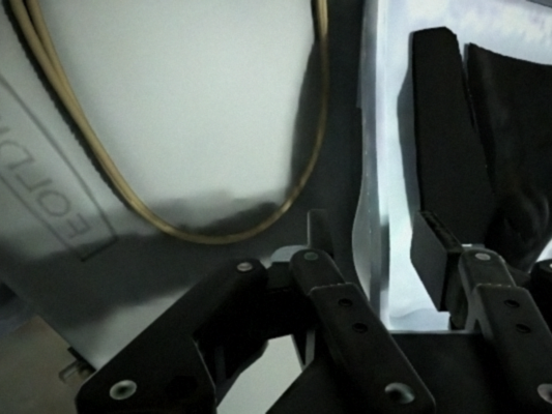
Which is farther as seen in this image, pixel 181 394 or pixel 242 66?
pixel 242 66

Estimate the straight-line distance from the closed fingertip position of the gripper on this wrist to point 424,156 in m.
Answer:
0.053

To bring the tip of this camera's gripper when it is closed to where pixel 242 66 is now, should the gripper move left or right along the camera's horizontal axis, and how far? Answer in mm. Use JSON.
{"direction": "left", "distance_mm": 48}

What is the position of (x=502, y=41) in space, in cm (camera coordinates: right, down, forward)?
(10.7, -7.8, 20.4)

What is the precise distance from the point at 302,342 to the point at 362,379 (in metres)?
0.052

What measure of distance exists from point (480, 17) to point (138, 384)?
196 millimetres

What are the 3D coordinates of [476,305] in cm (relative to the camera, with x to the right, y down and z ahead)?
(4.7, 2.3, 10.1)

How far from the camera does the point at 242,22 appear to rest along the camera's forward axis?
154 millimetres

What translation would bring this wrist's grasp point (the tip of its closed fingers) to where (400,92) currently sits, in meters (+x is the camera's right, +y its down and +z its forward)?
(0.018, -0.059, 0.019)

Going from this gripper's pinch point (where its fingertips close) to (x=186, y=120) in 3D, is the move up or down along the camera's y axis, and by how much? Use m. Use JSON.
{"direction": "up", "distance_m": 0.040}

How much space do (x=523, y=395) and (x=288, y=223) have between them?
127 millimetres

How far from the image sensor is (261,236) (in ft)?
0.608

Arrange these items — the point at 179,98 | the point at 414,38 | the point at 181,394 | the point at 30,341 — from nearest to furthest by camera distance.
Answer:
the point at 181,394 → the point at 179,98 → the point at 414,38 → the point at 30,341

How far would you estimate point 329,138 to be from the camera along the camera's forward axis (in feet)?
0.613

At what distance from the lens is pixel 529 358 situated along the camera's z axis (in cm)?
7.9

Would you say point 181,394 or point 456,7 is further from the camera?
point 456,7

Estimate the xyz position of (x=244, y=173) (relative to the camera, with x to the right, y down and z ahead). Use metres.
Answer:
(-0.012, -0.013, 0.172)

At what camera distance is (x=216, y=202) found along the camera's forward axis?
0.170 m

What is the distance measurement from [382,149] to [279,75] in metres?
0.048

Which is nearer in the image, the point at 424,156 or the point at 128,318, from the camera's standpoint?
the point at 128,318

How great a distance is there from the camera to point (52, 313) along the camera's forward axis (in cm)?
15.3

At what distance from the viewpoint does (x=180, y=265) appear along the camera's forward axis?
0.171 m

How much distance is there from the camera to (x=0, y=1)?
121 millimetres

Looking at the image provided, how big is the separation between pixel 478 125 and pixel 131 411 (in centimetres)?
19.7

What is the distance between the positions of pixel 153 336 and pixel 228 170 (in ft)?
0.283

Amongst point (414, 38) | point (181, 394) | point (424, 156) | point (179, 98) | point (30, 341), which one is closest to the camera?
point (181, 394)

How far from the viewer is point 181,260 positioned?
0.560 ft
